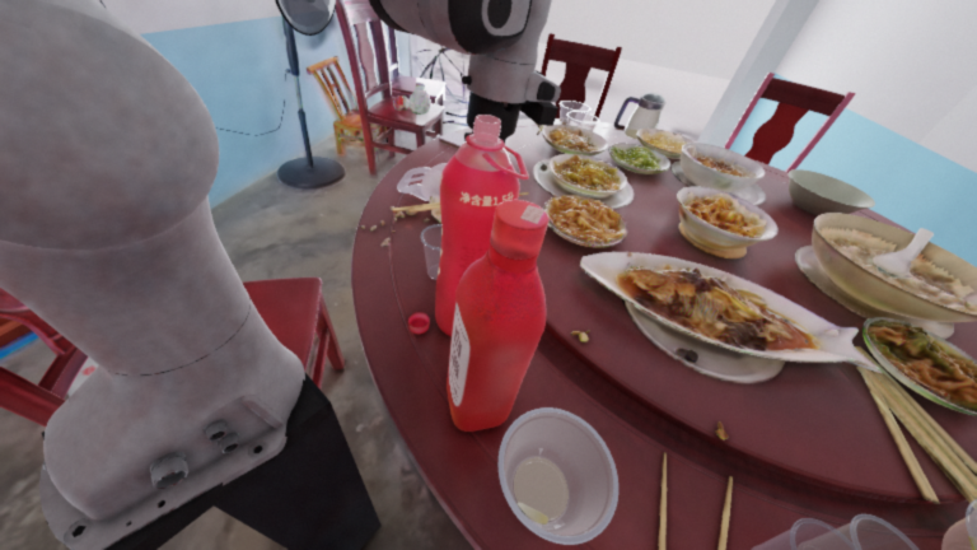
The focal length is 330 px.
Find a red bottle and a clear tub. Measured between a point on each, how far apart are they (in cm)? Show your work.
Red bottle: pixel (484, 368), depth: about 31.1 cm
Clear tub: pixel (554, 446), depth: about 39.9 cm
Offset in the image plane: about 14.4 cm
Depth offset = 39.9 - 31.1 = 8.8 cm
Total distance = sqrt(offset in the image plane^2 + depth offset^2) = sqrt(14.4^2 + 8.8^2) = 16.9 cm
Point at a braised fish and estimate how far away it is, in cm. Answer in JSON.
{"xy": [727, 311], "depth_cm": 54.6}
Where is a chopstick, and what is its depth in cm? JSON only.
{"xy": [664, 502], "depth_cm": 38.3}
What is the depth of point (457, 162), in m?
0.345
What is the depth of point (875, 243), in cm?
75.1
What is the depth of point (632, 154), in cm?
100.9
